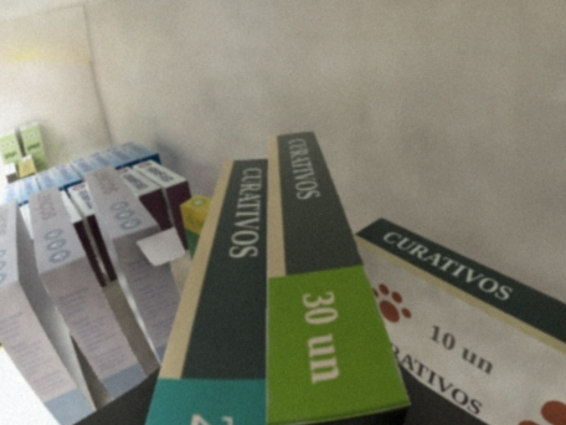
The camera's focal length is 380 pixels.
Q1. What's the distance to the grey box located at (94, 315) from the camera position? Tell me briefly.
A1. Estimated at 16.2 cm.

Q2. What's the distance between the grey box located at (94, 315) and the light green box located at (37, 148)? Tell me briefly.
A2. Roughly 51.6 cm in a straight line.

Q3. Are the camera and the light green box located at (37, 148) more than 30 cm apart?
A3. Yes.

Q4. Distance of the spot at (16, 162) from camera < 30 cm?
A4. No.

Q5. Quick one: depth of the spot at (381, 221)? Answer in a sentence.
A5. It's about 17.0 cm away.

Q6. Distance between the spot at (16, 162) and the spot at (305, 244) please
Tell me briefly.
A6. roughly 62.3 cm

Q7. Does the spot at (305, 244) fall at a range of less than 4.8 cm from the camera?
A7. No.

